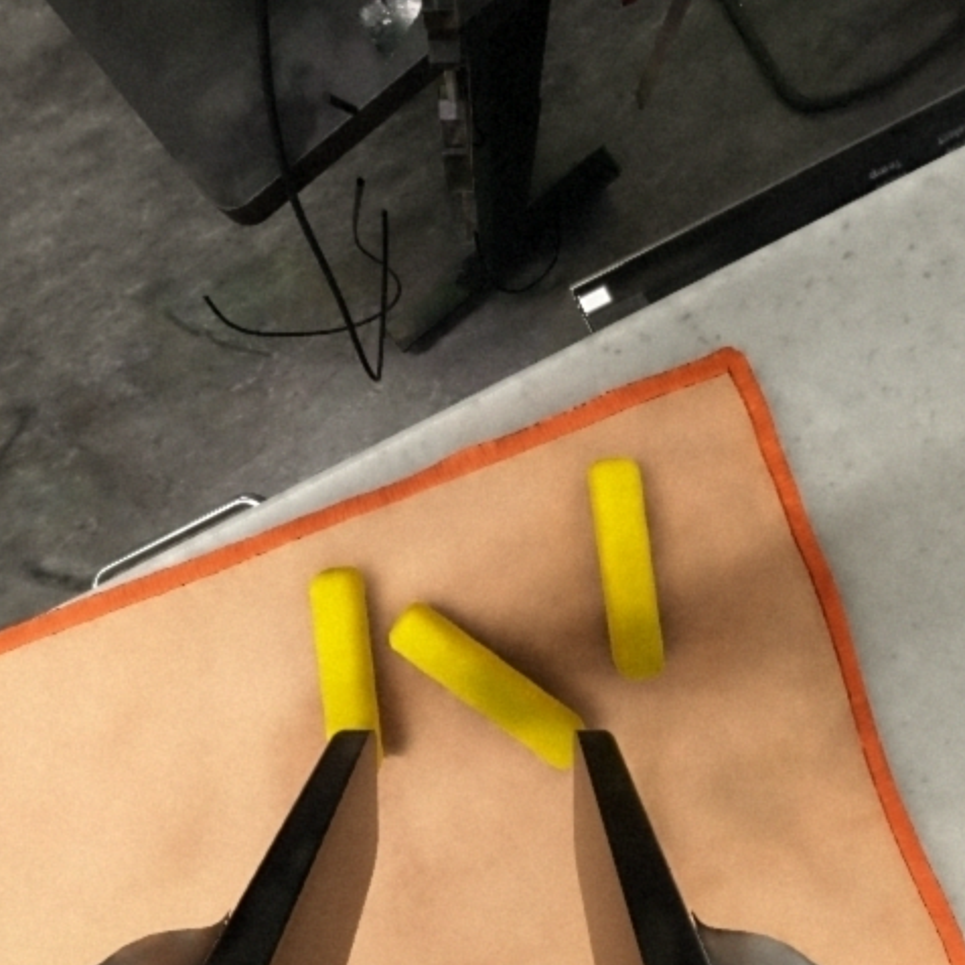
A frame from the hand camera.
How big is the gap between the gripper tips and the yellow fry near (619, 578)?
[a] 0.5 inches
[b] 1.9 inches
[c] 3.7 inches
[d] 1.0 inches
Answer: [b] 1.9 inches
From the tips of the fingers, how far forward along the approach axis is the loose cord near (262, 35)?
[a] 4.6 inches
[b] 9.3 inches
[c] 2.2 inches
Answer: [a] 4.6 inches
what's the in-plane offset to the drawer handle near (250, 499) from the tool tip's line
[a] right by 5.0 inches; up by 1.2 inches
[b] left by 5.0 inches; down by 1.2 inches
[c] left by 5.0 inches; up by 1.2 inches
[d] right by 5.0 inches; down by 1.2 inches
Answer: [c] left by 5.0 inches; up by 1.2 inches
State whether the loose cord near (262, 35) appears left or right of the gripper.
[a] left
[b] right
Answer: [a] left
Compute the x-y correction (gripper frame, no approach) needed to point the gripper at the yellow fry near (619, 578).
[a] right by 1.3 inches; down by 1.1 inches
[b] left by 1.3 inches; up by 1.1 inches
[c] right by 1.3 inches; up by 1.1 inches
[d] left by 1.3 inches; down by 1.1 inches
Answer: [c] right by 1.3 inches; up by 1.1 inches
